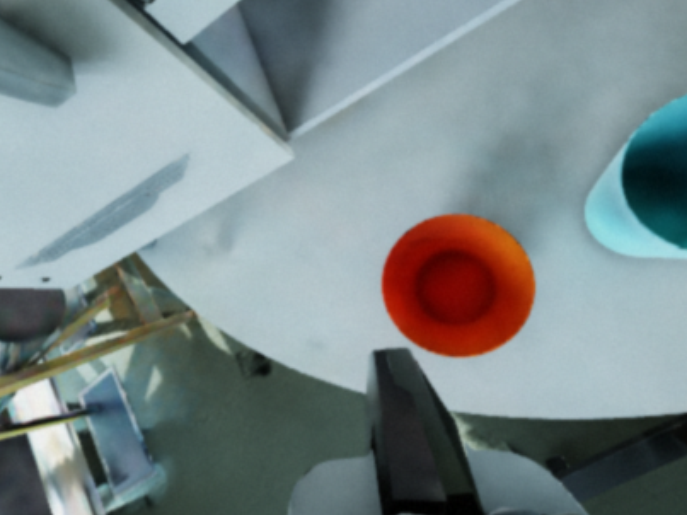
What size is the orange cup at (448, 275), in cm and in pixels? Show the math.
Physical span ≈ 7.7 cm
Opposite edges: (405, 232), (511, 338)
Span in the image = sqrt((511 - 405)^2 + (338 - 232)^2) = 150 px
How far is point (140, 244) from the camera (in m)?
0.289
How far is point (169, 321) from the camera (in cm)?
112.0
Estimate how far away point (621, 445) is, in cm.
71.0
